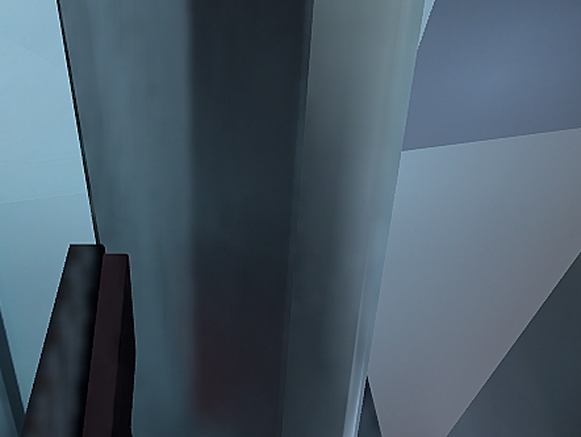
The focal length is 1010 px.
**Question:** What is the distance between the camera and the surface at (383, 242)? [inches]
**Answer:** About 1.9 inches.

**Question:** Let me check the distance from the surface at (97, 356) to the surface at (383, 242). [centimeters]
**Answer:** About 6.7 centimeters.

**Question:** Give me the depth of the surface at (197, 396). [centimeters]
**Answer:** About 9.9 centimeters.

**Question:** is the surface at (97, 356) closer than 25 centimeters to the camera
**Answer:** Yes.

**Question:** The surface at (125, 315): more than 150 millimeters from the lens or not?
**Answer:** No.

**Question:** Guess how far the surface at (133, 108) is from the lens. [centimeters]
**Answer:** About 14.0 centimeters.

